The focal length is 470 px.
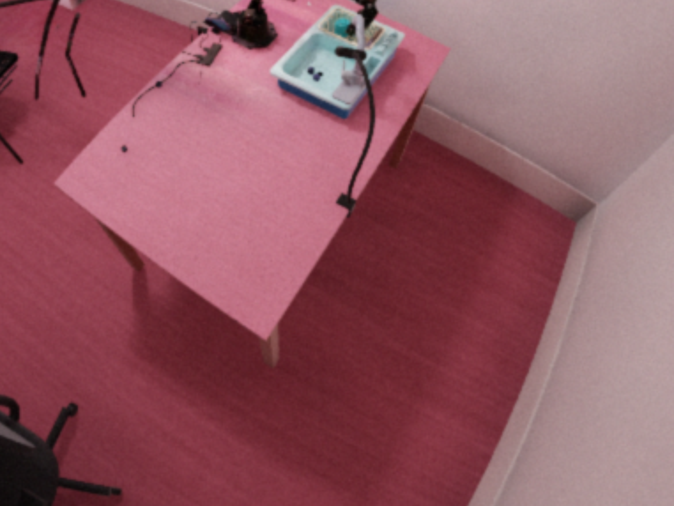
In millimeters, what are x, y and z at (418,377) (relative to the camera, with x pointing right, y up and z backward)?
(332, -507, -1837)

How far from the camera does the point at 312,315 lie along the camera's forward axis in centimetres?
189.0

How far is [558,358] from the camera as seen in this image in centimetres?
170.4

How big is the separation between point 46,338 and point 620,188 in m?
2.622

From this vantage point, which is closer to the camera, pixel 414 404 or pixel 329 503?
pixel 329 503

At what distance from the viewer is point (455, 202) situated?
2181 millimetres

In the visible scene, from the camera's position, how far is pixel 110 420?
1.617 meters

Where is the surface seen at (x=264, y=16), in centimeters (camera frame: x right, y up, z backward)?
(-23.8, 79.2, -141.6)

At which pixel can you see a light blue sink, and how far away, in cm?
[347,80], 132.4 cm

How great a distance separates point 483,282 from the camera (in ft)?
6.676

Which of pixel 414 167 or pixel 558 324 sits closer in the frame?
pixel 558 324

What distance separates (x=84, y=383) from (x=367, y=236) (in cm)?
136.6

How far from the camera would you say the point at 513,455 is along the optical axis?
155.8 centimetres

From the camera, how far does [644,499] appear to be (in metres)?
0.803

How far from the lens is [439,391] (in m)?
1.822

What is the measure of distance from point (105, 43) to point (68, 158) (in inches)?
33.78

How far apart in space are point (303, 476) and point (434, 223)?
4.056 ft

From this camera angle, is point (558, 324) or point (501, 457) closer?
point (501, 457)
